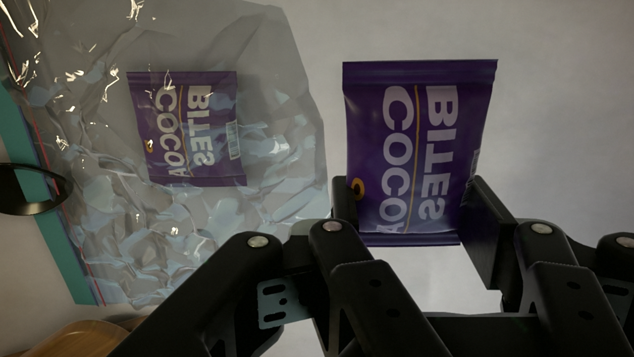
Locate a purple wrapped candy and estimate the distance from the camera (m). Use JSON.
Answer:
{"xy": [391, 167], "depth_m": 0.141}

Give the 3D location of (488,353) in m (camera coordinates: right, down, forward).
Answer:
(0.030, 0.031, 0.083)

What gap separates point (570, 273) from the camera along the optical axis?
0.311 feet

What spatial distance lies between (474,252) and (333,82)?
4.05 inches

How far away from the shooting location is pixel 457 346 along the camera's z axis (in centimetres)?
8.5

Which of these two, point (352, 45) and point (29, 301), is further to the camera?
point (29, 301)

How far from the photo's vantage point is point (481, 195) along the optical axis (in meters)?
0.144

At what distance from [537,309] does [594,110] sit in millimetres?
169

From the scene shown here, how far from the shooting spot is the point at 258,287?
4.36 inches

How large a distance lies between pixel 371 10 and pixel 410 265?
0.147 m

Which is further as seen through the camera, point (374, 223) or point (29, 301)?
point (29, 301)

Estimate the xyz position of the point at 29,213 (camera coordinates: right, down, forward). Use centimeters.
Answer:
(-14.6, 1.8, 24.2)

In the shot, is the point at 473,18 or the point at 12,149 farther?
the point at 12,149

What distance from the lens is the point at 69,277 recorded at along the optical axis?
27.3 cm

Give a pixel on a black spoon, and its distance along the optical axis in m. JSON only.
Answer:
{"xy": [14, 196], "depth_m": 0.241}

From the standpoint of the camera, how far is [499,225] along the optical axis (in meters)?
0.128

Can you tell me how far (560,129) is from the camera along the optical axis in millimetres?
229

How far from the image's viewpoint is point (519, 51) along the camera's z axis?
208 mm

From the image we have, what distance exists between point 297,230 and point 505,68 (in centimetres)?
13.7
